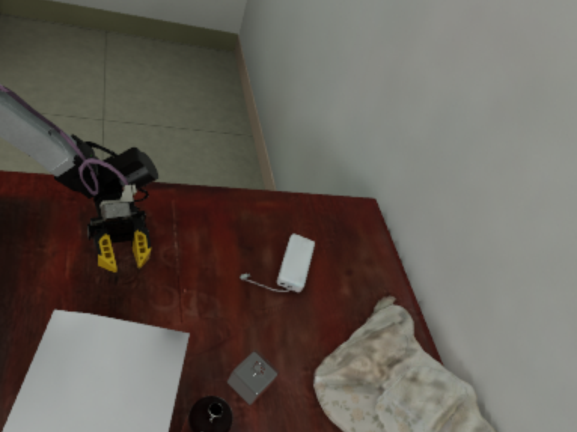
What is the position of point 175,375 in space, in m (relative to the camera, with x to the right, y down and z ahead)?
(-0.188, 0.268, 0.727)

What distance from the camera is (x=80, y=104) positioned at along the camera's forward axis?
2.41m

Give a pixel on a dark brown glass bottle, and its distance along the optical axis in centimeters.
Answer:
(214, 411), 79.3 centimeters

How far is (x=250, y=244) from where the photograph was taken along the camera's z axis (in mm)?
1131

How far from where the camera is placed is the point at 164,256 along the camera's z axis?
40.58 inches

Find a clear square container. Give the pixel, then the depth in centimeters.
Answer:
[258,372], 82.5 centimeters

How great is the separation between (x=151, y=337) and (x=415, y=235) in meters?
0.75

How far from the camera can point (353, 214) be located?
4.324 ft

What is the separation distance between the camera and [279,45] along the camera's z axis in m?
2.35

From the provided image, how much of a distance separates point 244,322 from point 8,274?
48.3cm

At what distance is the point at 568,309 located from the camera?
0.82m

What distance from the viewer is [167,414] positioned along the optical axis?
68.2 centimetres

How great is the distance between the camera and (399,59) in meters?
1.37

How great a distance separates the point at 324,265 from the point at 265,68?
1.65 meters

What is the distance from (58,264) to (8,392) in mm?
276

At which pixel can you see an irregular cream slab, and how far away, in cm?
(425, 408), 92.2 cm

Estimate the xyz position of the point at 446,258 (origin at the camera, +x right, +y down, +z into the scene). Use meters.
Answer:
(0.368, 0.113, 1.118)
